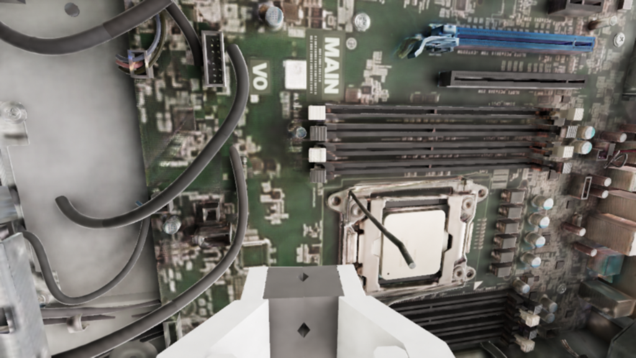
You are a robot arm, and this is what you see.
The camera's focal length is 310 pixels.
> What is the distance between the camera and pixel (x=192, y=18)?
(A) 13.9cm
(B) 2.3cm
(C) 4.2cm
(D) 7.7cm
(A)
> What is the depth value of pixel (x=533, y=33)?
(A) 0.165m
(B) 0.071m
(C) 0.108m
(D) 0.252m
(A)
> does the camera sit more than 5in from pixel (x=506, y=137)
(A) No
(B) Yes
(B)
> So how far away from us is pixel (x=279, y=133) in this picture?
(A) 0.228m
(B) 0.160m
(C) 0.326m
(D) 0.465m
(B)
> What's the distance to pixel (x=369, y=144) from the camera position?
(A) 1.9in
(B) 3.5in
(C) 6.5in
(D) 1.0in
(C)
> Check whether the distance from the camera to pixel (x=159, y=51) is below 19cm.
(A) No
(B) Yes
(B)
